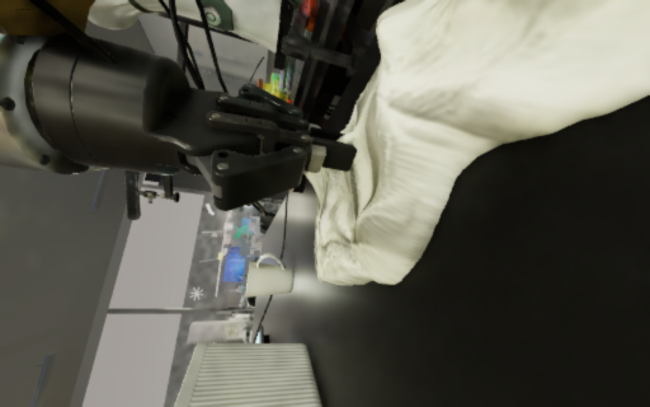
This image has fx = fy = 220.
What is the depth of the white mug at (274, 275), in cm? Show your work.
Real size ≈ 10.9 cm
Opposite edges: (247, 275), (294, 275)
Size in pixels = 294 − 247 = 47 px
Distance = focal length × real size ÷ size in pixels = 220 × 10.9 ÷ 47 = 51.0 cm
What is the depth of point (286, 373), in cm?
30.6
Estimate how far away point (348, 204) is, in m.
0.219
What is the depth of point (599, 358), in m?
0.068
